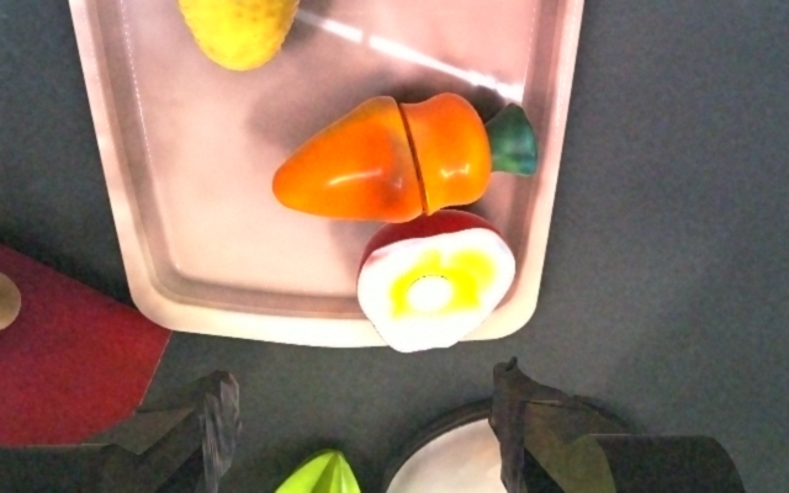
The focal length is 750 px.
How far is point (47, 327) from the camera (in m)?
0.250
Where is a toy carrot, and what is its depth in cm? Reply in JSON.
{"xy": [455, 171], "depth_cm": 21.8}
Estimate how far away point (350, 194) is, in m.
0.219
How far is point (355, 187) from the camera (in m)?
0.218
